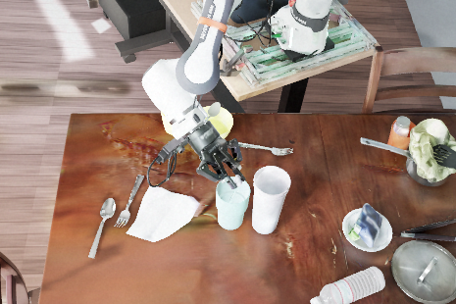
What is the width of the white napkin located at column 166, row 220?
0.13 m.

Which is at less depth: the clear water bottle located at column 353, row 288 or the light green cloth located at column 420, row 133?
The clear water bottle.

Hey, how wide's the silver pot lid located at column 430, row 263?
0.19 m.

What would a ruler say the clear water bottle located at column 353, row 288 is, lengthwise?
0.17 m.

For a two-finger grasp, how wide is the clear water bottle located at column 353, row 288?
0.06 m.

